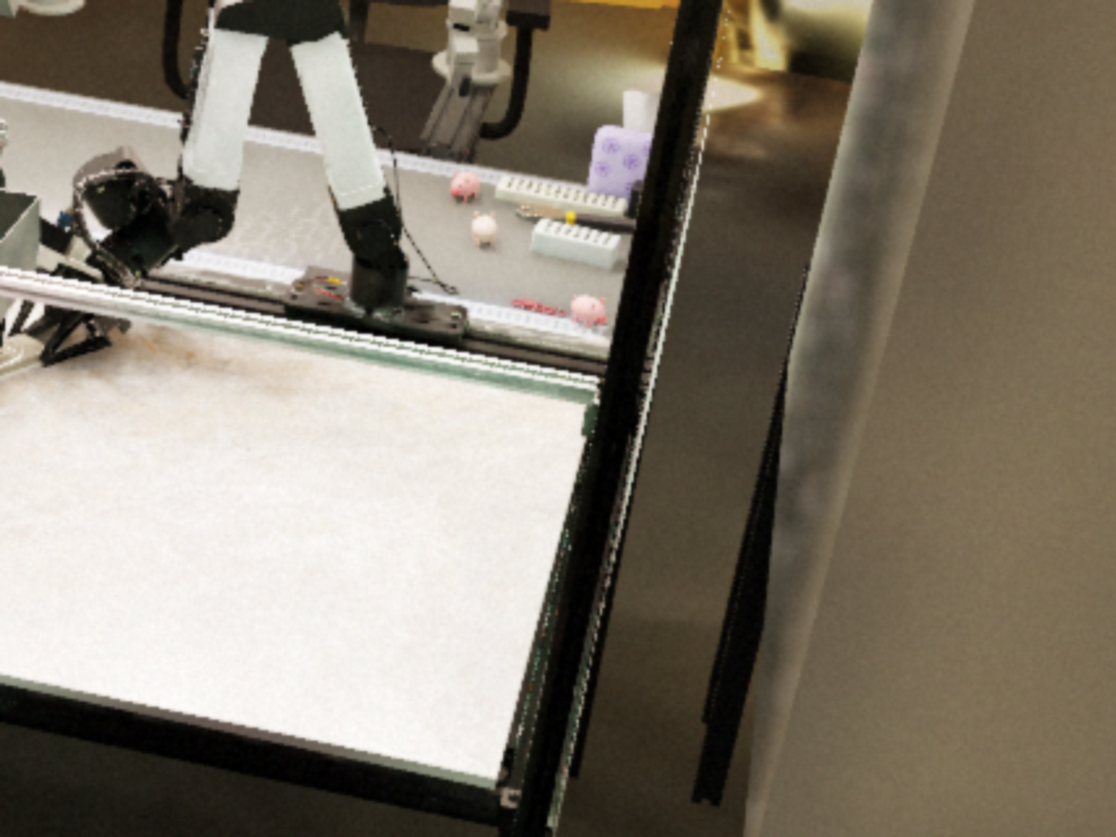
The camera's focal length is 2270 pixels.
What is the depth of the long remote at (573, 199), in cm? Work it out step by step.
Physical size ≈ 16.0 cm
Endpoints: (498, 187), (625, 208)
Apparent size = sqrt((625 - 498)^2 + (208 - 187)^2) = 129 px
Depth = focal length * physical size / apparent size = 2270 * 16.0 / 129 = 281.6 cm
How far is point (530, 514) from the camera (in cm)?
223.0
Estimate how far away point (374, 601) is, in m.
2.079
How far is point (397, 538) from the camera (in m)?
2.171
